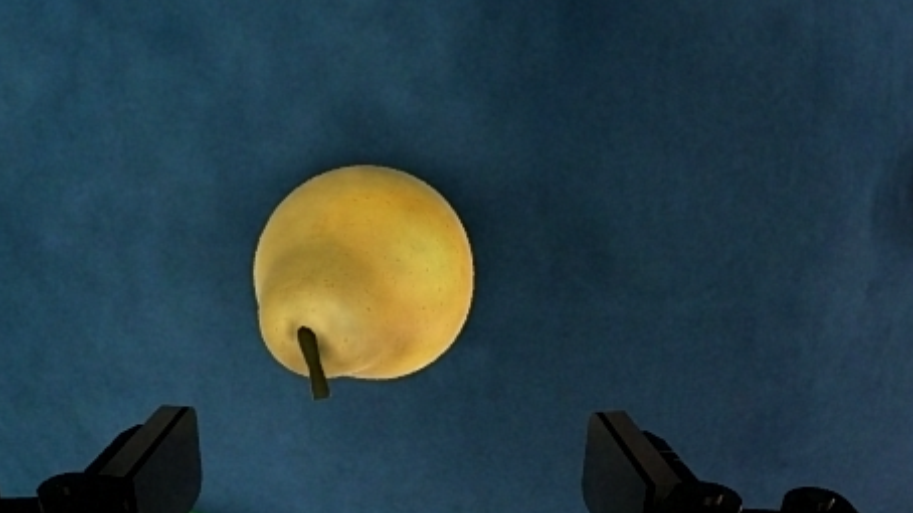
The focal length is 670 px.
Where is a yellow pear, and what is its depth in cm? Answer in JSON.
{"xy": [383, 288], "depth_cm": 18.5}
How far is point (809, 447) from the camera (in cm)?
28.5
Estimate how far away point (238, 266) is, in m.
0.263
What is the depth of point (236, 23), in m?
0.237
